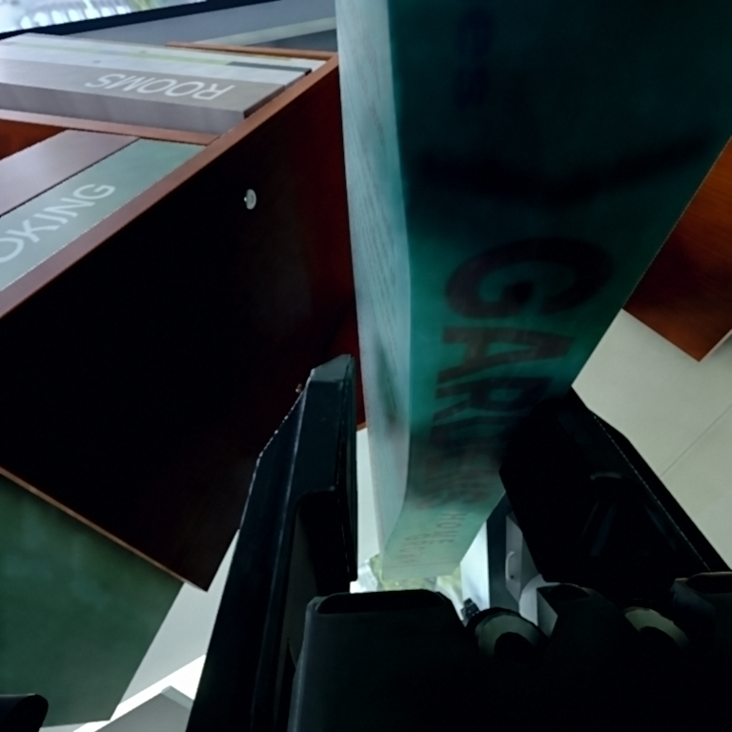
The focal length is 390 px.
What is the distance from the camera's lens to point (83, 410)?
0.11m

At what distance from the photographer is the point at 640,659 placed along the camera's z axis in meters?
0.02

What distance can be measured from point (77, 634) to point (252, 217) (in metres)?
0.17

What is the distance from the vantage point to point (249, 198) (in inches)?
6.15

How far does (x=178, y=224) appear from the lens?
0.407 feet

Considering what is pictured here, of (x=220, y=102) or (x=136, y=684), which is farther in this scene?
(x=136, y=684)

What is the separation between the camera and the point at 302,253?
0.717 ft

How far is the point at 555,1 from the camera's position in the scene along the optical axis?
26 mm

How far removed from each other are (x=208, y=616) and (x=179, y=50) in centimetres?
161.0

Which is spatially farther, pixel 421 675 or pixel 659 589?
pixel 659 589

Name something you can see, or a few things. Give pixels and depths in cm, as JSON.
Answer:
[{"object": "brownish mauve book", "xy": [39, 174], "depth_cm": 12.7}]

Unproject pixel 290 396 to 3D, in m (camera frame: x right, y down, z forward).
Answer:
(-0.049, 0.019, 0.249)

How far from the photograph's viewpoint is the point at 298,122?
18.2cm

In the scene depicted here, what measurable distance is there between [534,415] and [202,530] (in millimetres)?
169

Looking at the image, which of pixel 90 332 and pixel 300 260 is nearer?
pixel 90 332

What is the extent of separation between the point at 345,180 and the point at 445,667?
275 mm

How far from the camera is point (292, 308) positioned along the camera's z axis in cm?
22.2

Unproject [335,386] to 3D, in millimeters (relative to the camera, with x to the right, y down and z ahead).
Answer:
(-6, 4, 71)
